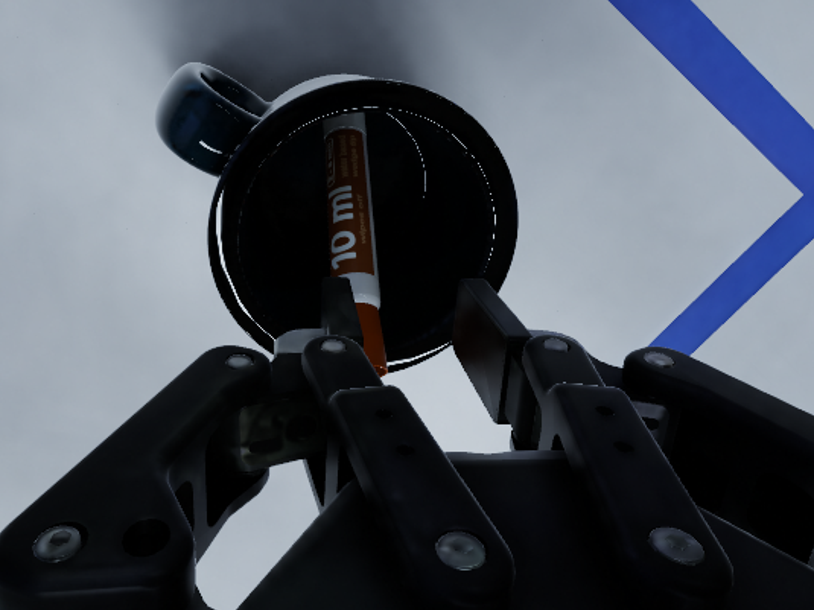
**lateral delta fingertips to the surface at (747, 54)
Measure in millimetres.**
right: 182 millimetres

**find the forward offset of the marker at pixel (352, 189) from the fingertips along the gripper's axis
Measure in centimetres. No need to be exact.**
7 centimetres

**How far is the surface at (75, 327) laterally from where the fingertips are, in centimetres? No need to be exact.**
left: 14 centimetres

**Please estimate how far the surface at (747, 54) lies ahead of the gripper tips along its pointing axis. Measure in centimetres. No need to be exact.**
13 centimetres

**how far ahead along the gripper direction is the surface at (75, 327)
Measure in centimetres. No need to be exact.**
13 centimetres

